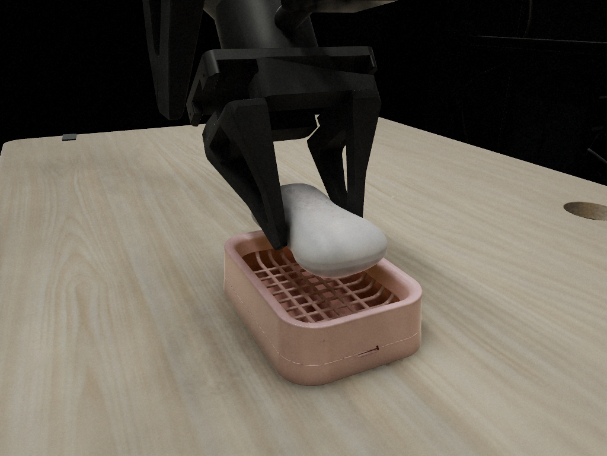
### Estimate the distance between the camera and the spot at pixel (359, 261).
25.1 cm

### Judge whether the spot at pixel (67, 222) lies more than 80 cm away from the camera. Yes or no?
no

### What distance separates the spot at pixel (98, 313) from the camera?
30.4 cm

